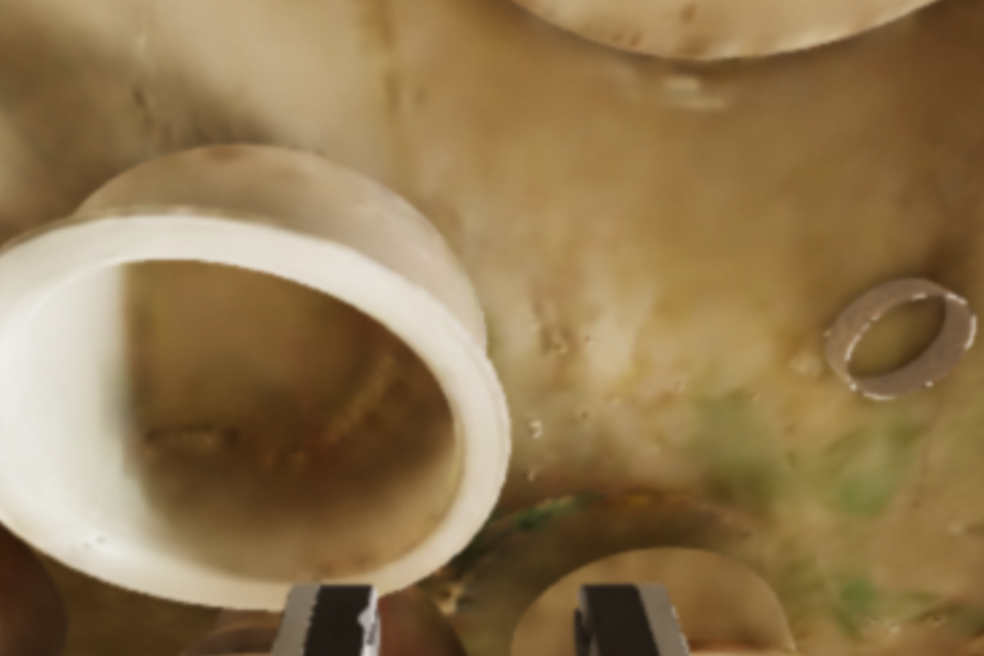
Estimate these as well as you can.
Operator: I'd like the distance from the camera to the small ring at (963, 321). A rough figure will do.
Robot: Roughly 21 cm from the viewpoint.
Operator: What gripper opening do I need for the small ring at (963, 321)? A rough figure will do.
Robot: About 5 cm, judging by the image.
